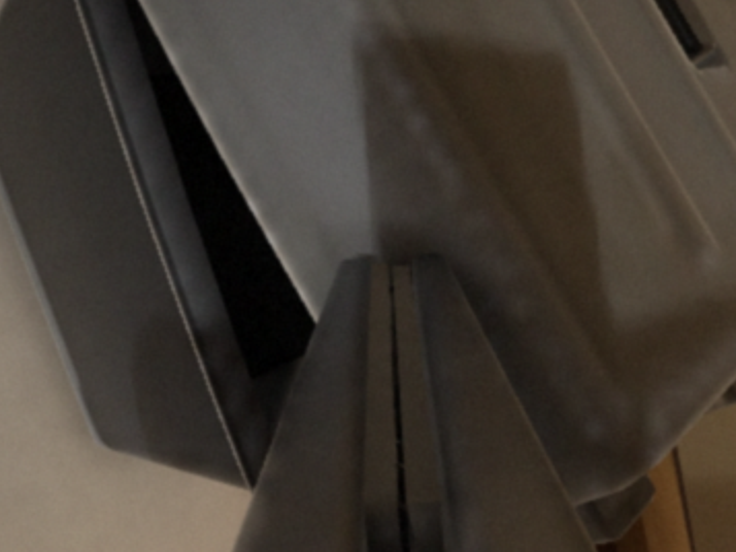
<question>What's the camera depth reading for the surface at 343,217? No need to be exact.</question>
<answer>0.09 m</answer>
<question>What's the depth to the surface at 487,174? No need to be exact.</question>
<answer>0.09 m</answer>
<question>Would you say the surface at 594,433 lies more than 0.1 m from where the camera is? Return a boolean.</question>
<answer>False</answer>
<question>Which is further off, the surface at 671,17 or the surface at 42,369?</question>
<answer>The surface at 42,369</answer>
<question>From the camera's point of view, is the surface at 240,548 more than 0.084 m away? Return a boolean.</question>
<answer>False</answer>
<question>Guess how far the surface at 223,550 is from the lens. No need to be exact.</question>
<answer>0.24 m</answer>
